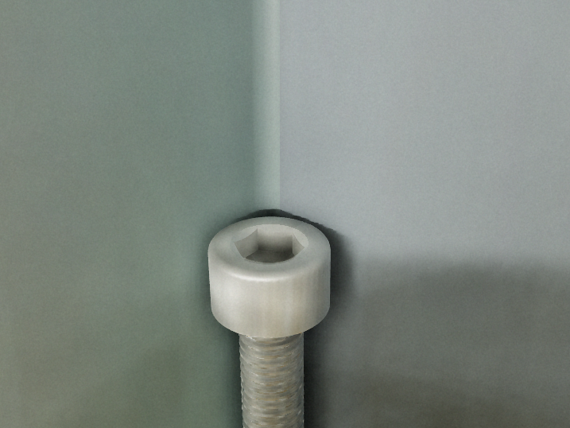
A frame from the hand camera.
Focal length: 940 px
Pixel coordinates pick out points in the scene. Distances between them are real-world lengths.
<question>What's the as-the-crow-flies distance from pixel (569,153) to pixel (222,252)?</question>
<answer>~1.4 in.</answer>
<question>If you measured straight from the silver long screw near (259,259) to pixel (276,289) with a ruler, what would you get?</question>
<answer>~0.3 in.</answer>
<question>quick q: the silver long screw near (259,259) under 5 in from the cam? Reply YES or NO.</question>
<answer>YES.</answer>
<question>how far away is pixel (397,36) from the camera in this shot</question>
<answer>~3.4 in.</answer>
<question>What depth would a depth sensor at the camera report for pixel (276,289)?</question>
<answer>~3.6 in.</answer>
